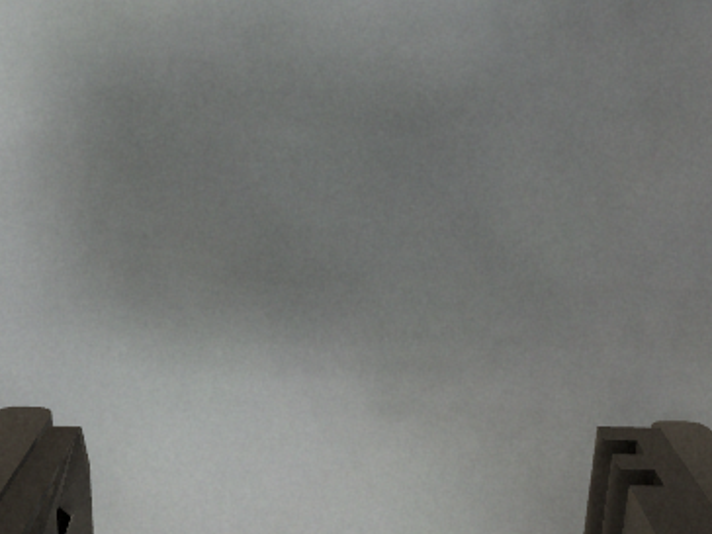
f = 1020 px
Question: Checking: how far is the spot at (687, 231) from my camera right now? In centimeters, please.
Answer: 15.1cm or so.

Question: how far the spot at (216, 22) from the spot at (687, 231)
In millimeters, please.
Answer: Looks like 73mm.

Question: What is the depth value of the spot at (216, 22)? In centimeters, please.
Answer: It's roughly 14.3cm from the lens.

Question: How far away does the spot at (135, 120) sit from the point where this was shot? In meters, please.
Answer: Approximately 0.147m.

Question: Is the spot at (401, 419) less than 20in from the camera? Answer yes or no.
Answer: yes

